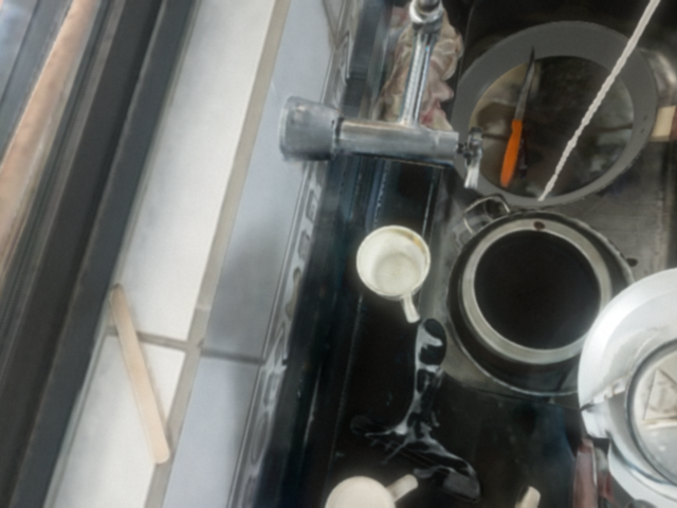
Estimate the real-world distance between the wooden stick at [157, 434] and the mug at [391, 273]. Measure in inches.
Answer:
approx. 13.6in
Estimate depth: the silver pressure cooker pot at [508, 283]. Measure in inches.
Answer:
approx. 25.4in
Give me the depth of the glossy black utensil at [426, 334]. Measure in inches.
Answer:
approx. 23.2in
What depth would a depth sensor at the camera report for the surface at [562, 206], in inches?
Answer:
approx. 30.3in
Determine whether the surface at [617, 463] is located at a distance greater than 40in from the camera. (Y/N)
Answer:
N
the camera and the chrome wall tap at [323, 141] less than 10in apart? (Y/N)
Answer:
N
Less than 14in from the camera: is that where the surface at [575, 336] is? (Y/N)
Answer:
N
